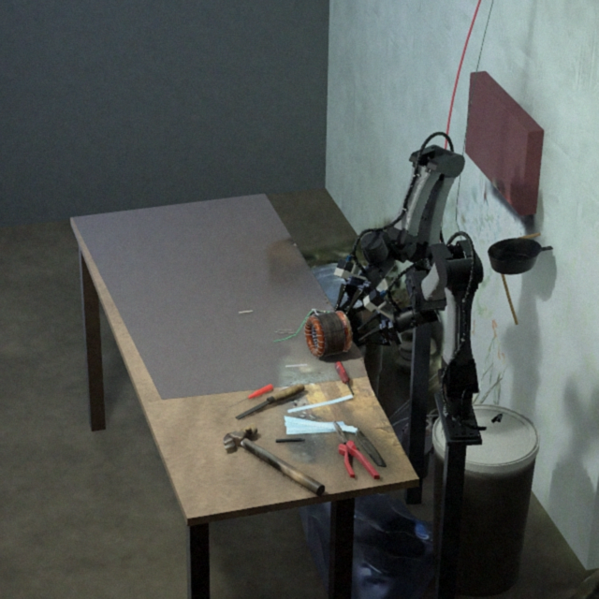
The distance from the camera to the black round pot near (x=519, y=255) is 476 cm.
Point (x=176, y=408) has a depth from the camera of 418 cm.
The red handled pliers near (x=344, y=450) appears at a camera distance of 401 cm.
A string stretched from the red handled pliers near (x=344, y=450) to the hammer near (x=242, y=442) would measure 24 cm.
